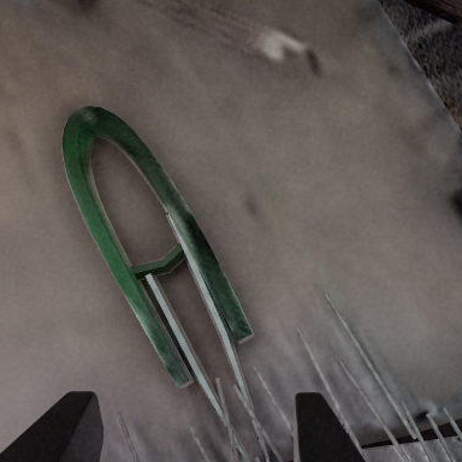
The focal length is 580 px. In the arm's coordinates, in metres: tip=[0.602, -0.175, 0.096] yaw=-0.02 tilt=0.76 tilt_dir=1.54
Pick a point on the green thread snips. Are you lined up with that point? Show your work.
Green thread snips: at (188, 227)
Spot straight below the gripper: (215, 408)
Offset right in the picture ≈ -0.007 m
Offset up in the picture ≈ 0.039 m
Picture right, in the arm's axes = (cos(yaw), sin(yaw)) = (cos(-0.02), sin(-0.02)) = (1.000, -0.020)
Picture up, in the arm's axes = (-sin(yaw), cos(yaw)) = (0.020, 1.000)
Move = offset right · picture right + offset up · picture up = -0.007 · (1.000, -0.020) + 0.039 · (0.020, 1.000) = (-0.006, 0.039) m
Goal = tip + move = (0.602, -0.175) + (-0.006, 0.039) = (0.596, -0.136) m
Length of the move = √((-0.006)² + 0.039²) = 0.039 m
Lined up (within 0.02 m)? 0.039 ≥ 0.02, so no
